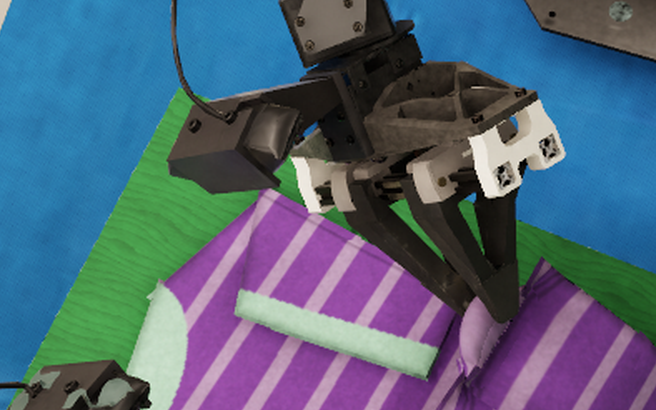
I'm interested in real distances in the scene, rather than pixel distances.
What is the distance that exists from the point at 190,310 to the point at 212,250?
0.035 m

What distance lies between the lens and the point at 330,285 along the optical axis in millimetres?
2157

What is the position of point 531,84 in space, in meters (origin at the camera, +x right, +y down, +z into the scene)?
(0.110, -0.065, 2.317)

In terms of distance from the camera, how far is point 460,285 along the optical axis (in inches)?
81.36

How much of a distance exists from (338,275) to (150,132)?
192 millimetres

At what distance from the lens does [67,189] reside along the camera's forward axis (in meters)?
2.290

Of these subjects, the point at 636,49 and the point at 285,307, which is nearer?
the point at 285,307

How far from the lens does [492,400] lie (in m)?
2.058

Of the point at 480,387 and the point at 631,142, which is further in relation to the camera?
the point at 631,142

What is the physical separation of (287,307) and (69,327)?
110 mm

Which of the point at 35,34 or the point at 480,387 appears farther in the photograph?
the point at 35,34

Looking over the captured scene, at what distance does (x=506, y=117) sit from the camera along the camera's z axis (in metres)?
1.982

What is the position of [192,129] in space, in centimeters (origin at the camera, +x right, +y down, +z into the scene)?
(-6.3, -3.5, 198.1)

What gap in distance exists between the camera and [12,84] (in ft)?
7.612

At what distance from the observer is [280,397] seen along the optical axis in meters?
2.133

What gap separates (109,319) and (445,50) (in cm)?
28.0

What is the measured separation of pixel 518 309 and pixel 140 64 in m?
0.352

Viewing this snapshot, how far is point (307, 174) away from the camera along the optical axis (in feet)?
6.846

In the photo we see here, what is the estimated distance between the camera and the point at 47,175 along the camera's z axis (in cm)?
229.4

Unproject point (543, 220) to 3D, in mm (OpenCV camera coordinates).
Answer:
(115, 8, 2279)

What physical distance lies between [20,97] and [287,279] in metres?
0.234
